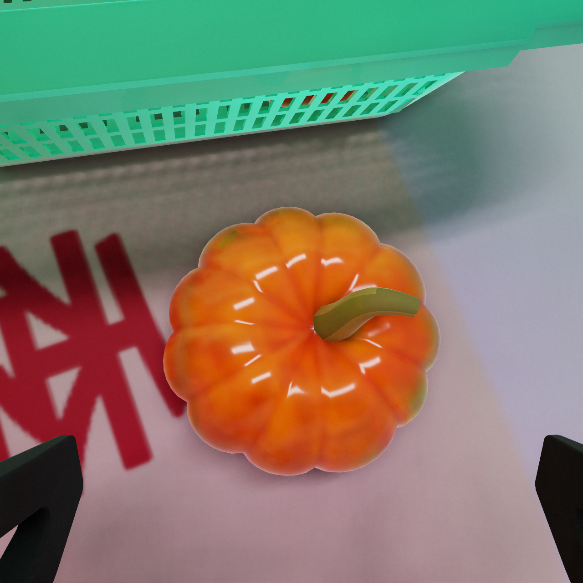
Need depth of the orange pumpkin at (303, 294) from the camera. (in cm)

approximately 14.7 centimetres

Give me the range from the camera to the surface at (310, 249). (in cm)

approximately 14.8 centimetres

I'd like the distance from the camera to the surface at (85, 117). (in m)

approximately 0.156 metres

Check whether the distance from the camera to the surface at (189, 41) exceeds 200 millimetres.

no

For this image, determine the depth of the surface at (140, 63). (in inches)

approximately 3.8 inches

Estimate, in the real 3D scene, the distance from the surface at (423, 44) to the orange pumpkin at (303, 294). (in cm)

approximately 7.1 centimetres

